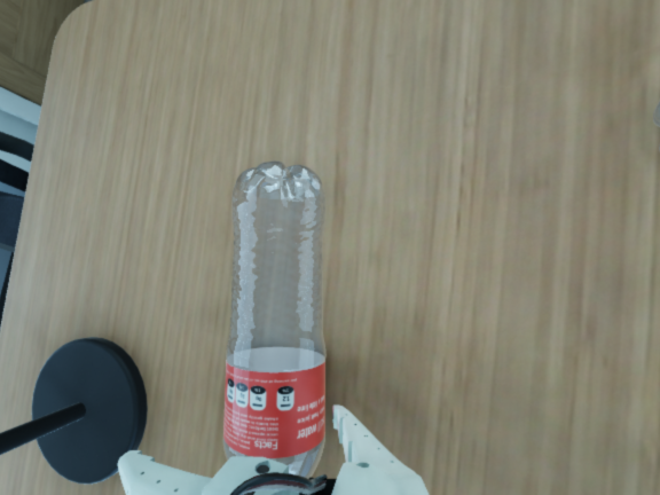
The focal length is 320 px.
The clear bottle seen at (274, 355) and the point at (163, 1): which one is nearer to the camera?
The clear bottle seen at (274, 355).
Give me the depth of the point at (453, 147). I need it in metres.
I'd say 0.226 m.
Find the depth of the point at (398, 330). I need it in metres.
Approximately 0.222 m.
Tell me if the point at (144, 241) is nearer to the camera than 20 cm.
No
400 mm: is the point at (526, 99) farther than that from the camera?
No
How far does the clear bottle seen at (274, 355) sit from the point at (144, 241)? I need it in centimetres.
I'd say 18.0 cm.
